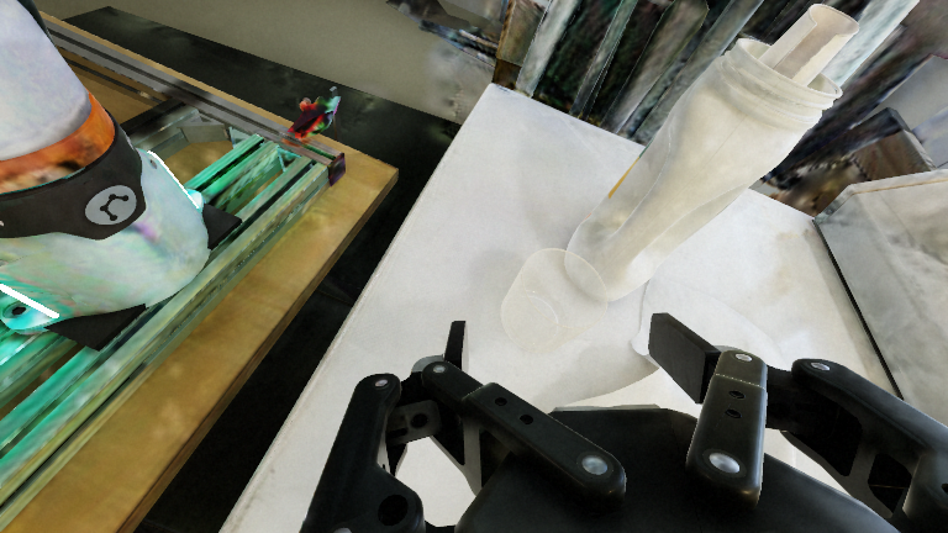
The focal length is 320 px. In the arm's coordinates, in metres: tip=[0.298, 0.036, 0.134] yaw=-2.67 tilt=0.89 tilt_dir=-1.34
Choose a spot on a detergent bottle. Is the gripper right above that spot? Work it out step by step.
Detergent bottle: pixel (702, 168)
Spot straight below the gripper: (497, 373)
Gap right in the picture ≈ 0.096 m
Gap up in the picture ≈ 0.092 m
Picture right, in the arm's axes = (cos(yaw), sin(yaw)) = (cos(-2.67), sin(-2.67)) = (-0.891, -0.454)
Picture up, in the arm's axes = (-sin(yaw), cos(yaw)) = (0.454, -0.891)
Move = gap right · picture right + gap up · picture up = 0.096 · (-0.891, -0.454) + 0.092 · (0.454, -0.891) = (-0.044, -0.126) m
Target = tip + move = (0.298, 0.036) + (-0.044, -0.126) = (0.254, -0.090) m
Distance to move = √((-0.044)² + (-0.126)²) = 0.133 m
Lined up (within 0.02 m)? 0.133 ≥ 0.02, so no
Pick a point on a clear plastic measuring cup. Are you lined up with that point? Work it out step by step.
Clear plastic measuring cup: pixel (572, 306)
Spot straight below the gripper: (497, 373)
Gap right in the picture ≈ 0.064 m
Gap up in the picture ≈ 0.054 m
Picture right, in the arm's axes = (cos(yaw), sin(yaw)) = (cos(-2.67), sin(-2.67)) = (-0.891, -0.454)
Picture up, in the arm's axes = (-sin(yaw), cos(yaw)) = (0.454, -0.891)
Move = gap right · picture right + gap up · picture up = 0.064 · (-0.891, -0.454) + 0.054 · (0.454, -0.891) = (-0.033, -0.077) m
Target = tip + move = (0.298, 0.036) + (-0.033, -0.077) = (0.265, -0.041) m
Distance to move = √((-0.033)² + (-0.077)²) = 0.084 m
Lined up (within 0.02 m)? 0.084 ≥ 0.02, so no
